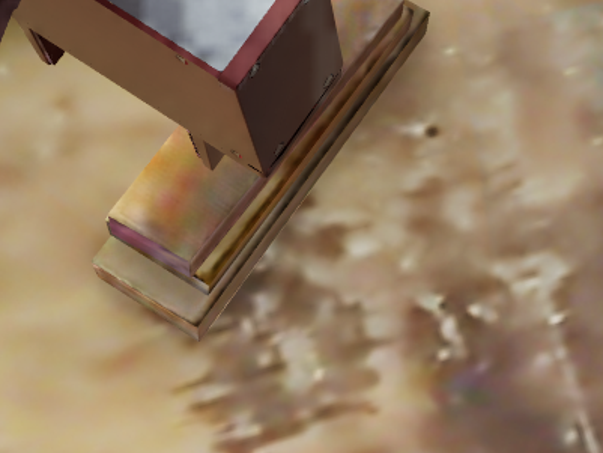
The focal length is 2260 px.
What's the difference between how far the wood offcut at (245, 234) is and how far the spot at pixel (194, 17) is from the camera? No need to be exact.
Approx. 12 in
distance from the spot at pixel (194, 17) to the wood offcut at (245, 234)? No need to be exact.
Approx. 12 in
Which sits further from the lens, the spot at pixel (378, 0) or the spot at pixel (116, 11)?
The spot at pixel (378, 0)
